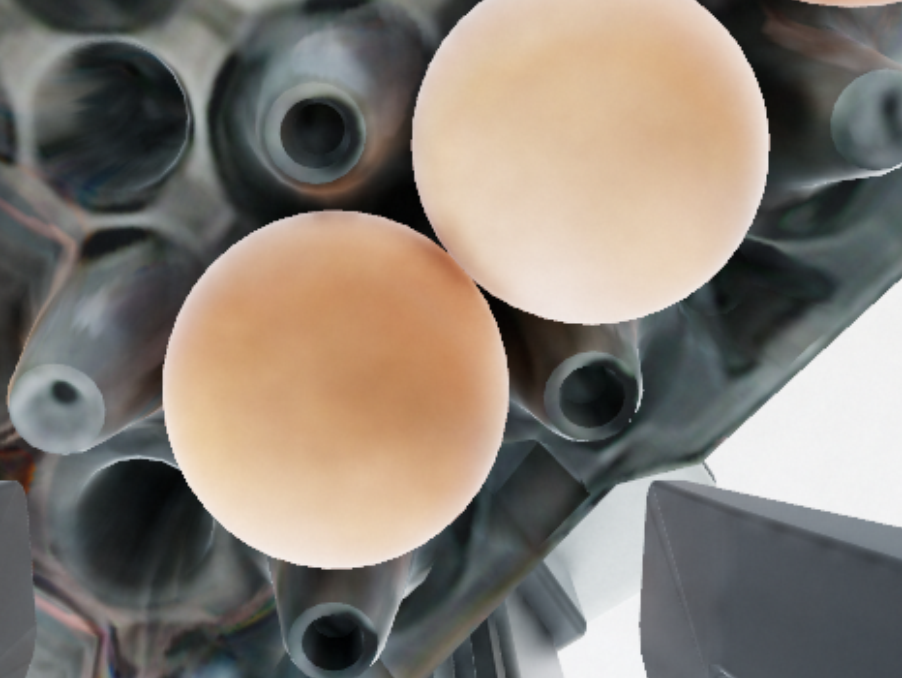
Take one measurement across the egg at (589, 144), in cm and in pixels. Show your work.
Physical span ≈ 3.4 cm
Edge pixels: (412, 144), (768, 144)
Span in pixels = 768 - 412 = 356 px
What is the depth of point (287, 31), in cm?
11.8
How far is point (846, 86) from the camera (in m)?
0.098
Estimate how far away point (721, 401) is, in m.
0.133
